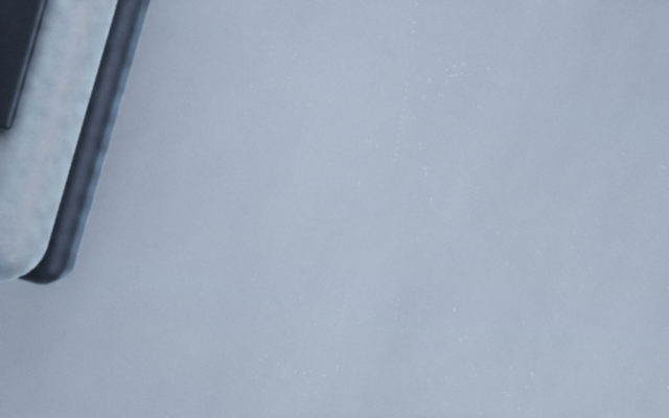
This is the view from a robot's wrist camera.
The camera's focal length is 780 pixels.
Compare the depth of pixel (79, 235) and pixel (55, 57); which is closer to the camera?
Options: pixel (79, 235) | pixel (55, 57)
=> pixel (55, 57)
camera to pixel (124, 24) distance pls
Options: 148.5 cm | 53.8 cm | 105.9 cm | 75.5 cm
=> 75.5 cm
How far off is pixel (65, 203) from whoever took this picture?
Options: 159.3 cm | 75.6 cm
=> 75.6 cm
